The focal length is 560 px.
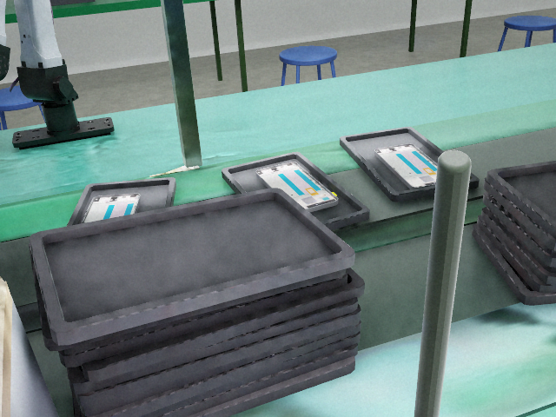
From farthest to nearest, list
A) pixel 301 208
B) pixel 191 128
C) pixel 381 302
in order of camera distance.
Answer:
1. pixel 191 128
2. pixel 381 302
3. pixel 301 208

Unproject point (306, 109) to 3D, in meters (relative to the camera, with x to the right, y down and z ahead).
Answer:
(0.063, -0.220, 1.242)

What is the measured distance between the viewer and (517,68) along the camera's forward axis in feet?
4.697

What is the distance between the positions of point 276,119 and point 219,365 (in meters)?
0.777

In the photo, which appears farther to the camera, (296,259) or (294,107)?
(294,107)

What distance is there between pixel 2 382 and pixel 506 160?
0.883 metres

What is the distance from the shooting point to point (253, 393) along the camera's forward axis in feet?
1.731

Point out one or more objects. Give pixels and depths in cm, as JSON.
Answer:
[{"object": "black tray", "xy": [146, 338], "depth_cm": 46.8}]

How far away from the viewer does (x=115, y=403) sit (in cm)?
47.1

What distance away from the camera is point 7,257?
0.781m

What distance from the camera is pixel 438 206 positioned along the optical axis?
0.311 m

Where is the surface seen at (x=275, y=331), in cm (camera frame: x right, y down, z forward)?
(-0.2, 11.3, 51.2)

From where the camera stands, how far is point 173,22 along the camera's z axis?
88.3 centimetres

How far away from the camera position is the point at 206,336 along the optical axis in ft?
1.581

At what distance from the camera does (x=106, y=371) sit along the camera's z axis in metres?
0.450

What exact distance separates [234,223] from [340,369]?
182mm

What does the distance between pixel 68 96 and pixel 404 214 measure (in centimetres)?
70.3

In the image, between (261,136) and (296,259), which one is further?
(261,136)
